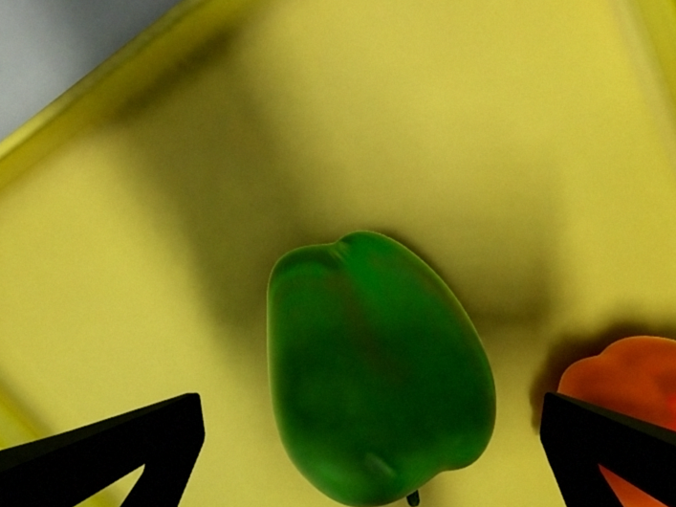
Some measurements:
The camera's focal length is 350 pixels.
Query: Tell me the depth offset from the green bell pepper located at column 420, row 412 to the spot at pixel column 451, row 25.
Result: Around 2.8 cm.
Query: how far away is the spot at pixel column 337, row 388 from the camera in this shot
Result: Around 9.2 cm.
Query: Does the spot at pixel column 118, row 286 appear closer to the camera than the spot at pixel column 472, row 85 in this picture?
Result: No.
